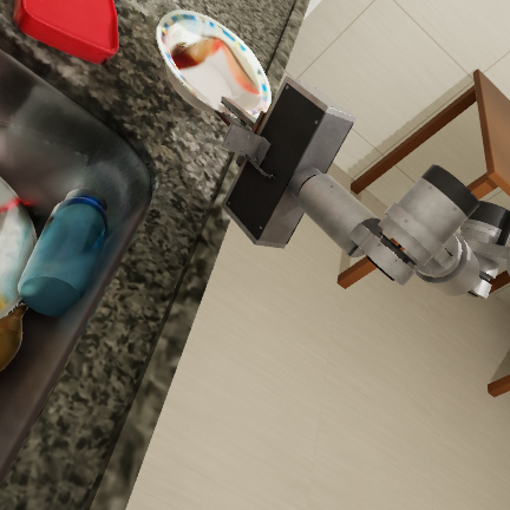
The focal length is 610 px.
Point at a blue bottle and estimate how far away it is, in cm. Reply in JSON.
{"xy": [76, 265], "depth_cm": 61.5}
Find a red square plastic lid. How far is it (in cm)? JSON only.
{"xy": [85, 11], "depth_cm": 72.6}
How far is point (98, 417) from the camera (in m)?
0.50
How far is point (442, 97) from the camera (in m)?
2.53
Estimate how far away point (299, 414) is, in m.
1.85
